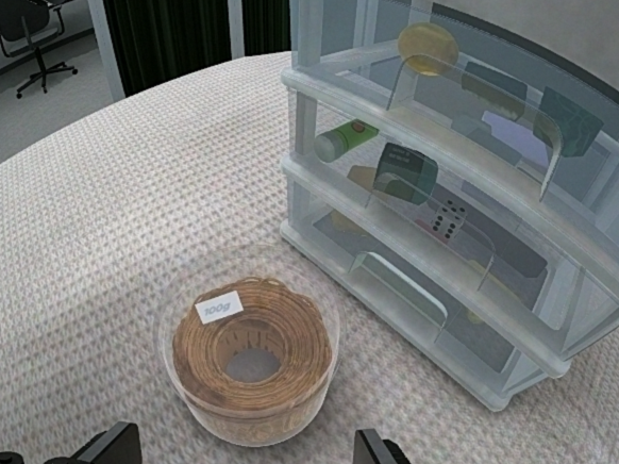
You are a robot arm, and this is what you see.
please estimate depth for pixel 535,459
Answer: I'd estimate 158 millimeters.
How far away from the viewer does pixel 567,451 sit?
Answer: Somewhere near 159 millimeters.
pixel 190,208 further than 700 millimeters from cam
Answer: No.
